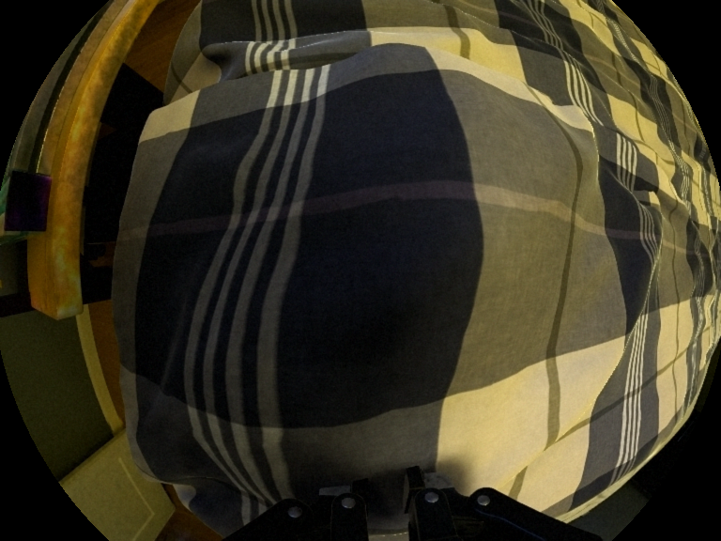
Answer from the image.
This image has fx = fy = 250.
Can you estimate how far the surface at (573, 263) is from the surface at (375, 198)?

The distance separating the surface at (375, 198) and the surface at (573, 263) is roughly 4.6 inches.

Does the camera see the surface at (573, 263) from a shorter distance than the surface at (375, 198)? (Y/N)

N.

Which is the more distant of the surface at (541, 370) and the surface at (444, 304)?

Between the surface at (541, 370) and the surface at (444, 304), the greater distance from the camera belongs to the surface at (541, 370).

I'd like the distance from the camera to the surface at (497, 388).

The camera is separated from the surface at (497, 388) by 3.7 inches.

